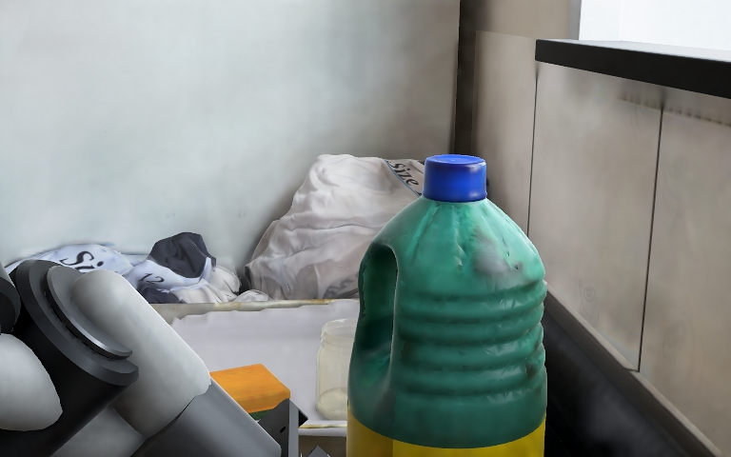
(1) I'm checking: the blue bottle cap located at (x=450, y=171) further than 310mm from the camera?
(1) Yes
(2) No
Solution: (1)
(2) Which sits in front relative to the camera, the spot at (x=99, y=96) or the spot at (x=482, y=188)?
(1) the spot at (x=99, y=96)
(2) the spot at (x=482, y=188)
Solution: (2)
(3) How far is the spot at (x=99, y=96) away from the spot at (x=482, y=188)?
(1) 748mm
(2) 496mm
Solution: (1)
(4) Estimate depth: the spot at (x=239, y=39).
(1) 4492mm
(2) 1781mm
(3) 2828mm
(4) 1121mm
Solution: (4)
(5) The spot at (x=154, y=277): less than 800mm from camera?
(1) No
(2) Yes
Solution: (1)
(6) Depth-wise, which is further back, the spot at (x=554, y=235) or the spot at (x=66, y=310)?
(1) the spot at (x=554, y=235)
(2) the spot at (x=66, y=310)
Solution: (1)
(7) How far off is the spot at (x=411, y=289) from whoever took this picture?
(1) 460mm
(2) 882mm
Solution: (1)
